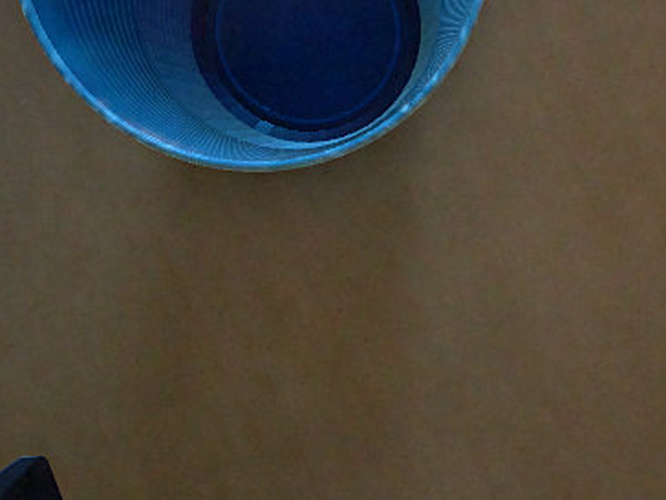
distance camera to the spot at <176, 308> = 24.1 cm
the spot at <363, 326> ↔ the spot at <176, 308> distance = 4.6 cm
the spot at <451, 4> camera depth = 18.7 cm
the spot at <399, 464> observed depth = 23.8 cm
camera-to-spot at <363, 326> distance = 23.8 cm
